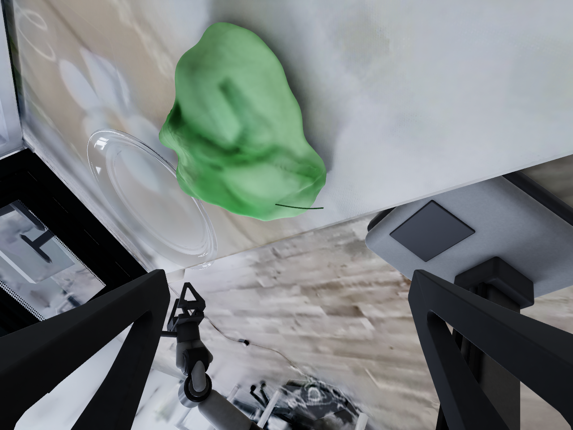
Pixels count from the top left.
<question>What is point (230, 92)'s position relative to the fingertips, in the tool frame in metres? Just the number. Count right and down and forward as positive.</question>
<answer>(-0.037, -0.054, 0.125)</answer>
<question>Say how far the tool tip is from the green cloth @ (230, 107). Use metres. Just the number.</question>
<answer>0.137</answer>
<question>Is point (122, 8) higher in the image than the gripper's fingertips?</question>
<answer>Yes</answer>
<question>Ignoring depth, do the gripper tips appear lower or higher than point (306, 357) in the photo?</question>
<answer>Higher</answer>
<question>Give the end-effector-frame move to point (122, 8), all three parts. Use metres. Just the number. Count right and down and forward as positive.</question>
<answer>(-0.148, -0.112, 0.237)</answer>
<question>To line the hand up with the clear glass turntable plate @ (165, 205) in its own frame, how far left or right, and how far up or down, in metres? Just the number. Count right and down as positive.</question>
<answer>(-0.176, 0.116)</answer>
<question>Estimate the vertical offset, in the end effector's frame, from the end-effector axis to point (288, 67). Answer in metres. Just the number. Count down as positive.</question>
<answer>-0.067</answer>
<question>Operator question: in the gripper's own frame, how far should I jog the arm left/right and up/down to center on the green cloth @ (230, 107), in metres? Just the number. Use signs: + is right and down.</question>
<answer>(-0.038, -0.044)</answer>
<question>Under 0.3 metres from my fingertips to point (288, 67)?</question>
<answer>Yes</answer>
